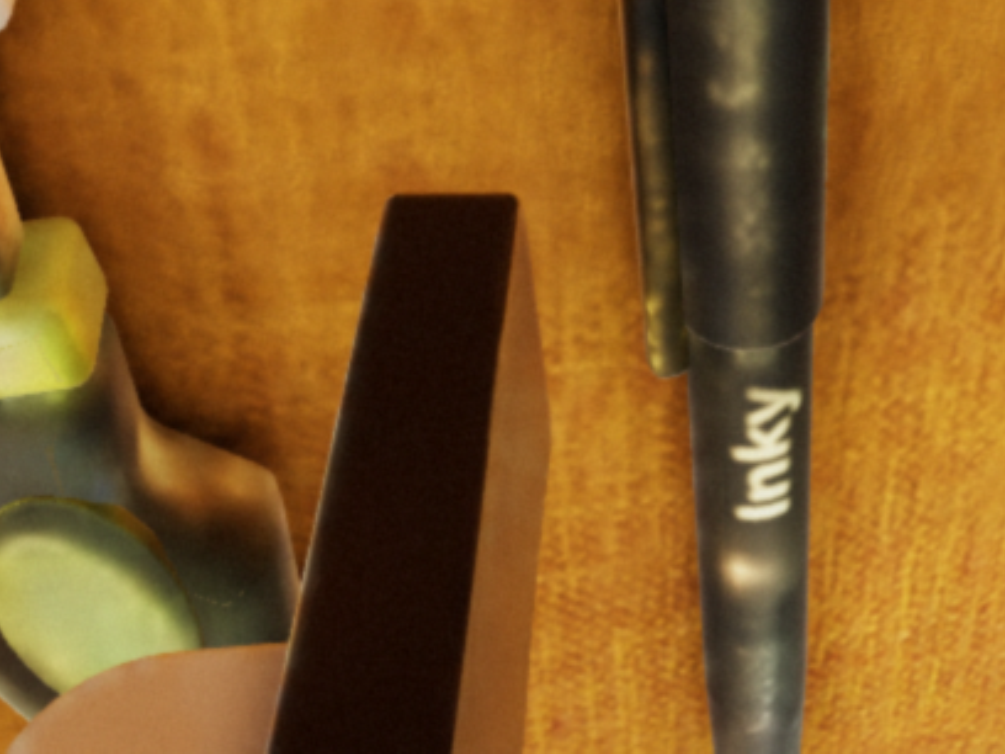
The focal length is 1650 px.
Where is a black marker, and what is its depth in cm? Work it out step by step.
Location: (742, 484)
Edge pixels: (697, 539), (809, 539)
Size in the image = 809 - 697 = 112 px
True size ≈ 1.2 cm
Depth = focal length · true size / size in the image = 1650 · 1.2 / 112 = 17.7 cm
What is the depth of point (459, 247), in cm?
8.3
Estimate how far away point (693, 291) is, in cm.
15.1
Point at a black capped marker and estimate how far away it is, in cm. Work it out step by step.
Location: (752, 227)
Edge pixels: (623, 77), (827, 77)
Size in the image = 827 - 623 = 204 px
True size ≈ 1.7 cm
Depth = focal length · true size / size in the image = 1650 · 1.7 / 204 = 13.8 cm
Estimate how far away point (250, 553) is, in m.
0.153
